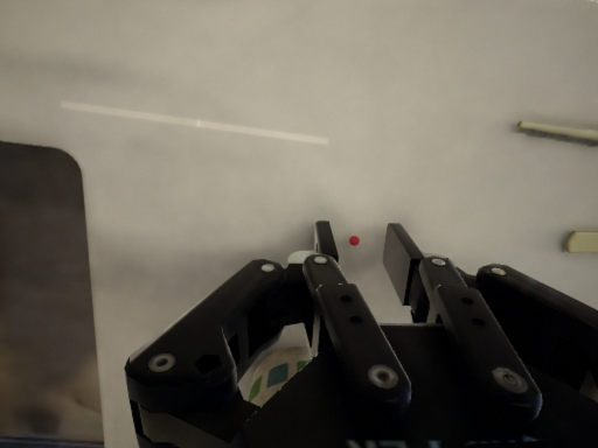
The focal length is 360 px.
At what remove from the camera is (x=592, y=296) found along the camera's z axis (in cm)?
19.7

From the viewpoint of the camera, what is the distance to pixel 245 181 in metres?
0.167

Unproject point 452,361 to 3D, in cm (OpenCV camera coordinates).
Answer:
(3.7, 3.3, 8.5)

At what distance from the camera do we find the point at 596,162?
0.555ft

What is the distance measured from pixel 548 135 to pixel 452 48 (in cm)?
6.2

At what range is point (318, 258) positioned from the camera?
0.124m

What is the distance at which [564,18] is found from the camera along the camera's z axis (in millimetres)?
146

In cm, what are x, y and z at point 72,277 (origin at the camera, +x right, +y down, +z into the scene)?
(-22.9, 5.4, 36.3)

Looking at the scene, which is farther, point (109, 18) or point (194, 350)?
point (109, 18)

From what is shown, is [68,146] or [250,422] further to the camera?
[68,146]

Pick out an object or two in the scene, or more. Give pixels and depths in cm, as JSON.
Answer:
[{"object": "thin beige rod", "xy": [565, 130], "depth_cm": 15.8}]

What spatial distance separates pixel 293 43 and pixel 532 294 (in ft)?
0.412

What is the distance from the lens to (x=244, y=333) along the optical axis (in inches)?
4.11

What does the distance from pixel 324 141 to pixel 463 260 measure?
9.6cm

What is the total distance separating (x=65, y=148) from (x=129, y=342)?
0.106 metres

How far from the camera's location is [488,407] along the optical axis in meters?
0.070

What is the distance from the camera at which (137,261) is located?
18.0cm

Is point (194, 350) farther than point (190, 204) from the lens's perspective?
No
